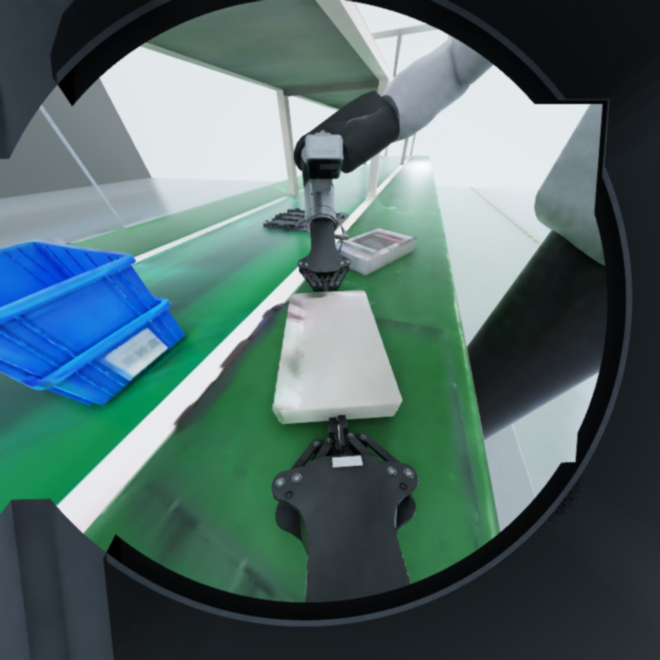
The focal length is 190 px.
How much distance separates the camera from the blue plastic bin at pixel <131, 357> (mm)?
About 234 millimetres.
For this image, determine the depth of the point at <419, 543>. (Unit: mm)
About 142 millimetres.
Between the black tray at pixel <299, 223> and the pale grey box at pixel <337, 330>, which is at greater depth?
The black tray.
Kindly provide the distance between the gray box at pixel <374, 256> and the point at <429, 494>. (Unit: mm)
About 395 millimetres.
